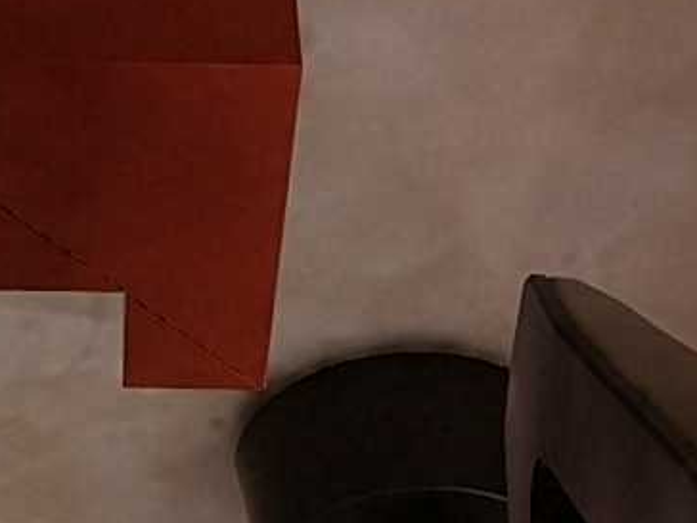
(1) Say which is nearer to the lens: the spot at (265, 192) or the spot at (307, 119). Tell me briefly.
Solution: The spot at (265, 192) is closest.
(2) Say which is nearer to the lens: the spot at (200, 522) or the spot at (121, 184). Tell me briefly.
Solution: The spot at (121, 184) is closest.
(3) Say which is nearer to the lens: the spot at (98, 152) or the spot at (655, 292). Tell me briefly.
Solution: The spot at (98, 152) is closest.
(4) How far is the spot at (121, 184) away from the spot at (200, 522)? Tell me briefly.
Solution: Around 13.7 cm, point to point.
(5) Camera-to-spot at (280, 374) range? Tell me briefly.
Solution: About 27.6 cm from the camera.
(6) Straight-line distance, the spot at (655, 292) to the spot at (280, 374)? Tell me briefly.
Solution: Roughly 4.9 cm.
